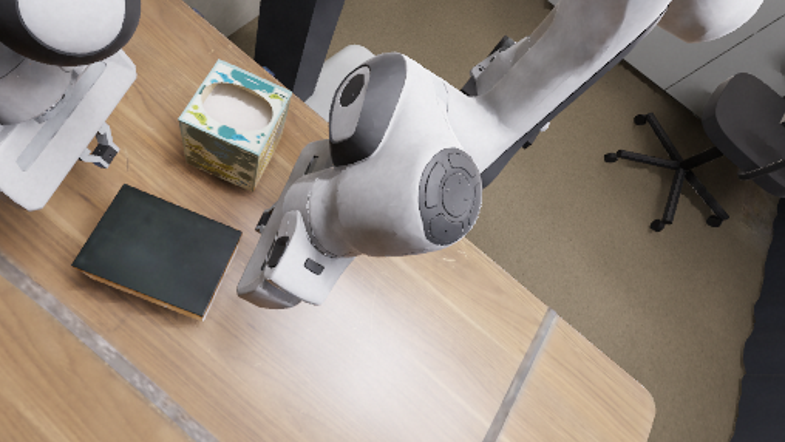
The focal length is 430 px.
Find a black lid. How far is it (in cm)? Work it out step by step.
Position in the image: (156, 261)
Edges: (97, 225), (223, 276)
Span in pixels = √((223 - 97)² + (276 - 225)²) = 136 px
Actual span ≈ 16.1 cm
Distance from the camera = focal length × actual span / span in pixels = 430 × 16.1 / 136 = 50.9 cm
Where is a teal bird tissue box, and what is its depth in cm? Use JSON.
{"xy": [237, 113], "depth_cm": 59.6}
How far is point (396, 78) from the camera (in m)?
0.344
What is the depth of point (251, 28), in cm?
188.1
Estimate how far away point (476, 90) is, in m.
0.834
